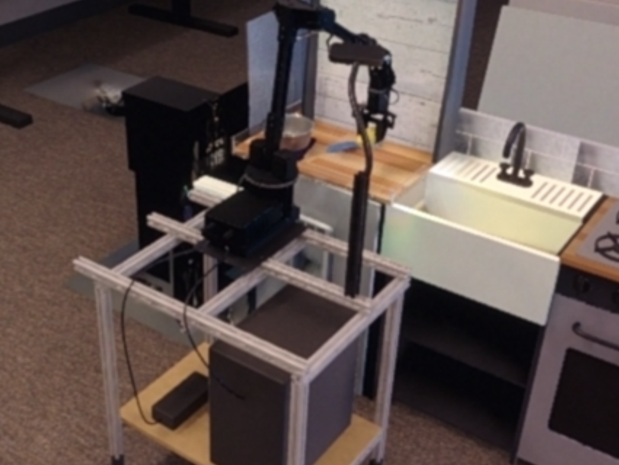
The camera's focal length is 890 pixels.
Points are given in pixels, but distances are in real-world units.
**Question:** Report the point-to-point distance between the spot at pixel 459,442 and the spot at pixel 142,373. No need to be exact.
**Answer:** 0.7 metres

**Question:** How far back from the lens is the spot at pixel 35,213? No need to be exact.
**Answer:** 2.7 metres

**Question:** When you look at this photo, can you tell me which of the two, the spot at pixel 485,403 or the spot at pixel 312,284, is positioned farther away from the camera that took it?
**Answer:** the spot at pixel 485,403

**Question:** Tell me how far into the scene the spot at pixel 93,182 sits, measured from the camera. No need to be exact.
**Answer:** 2.9 metres

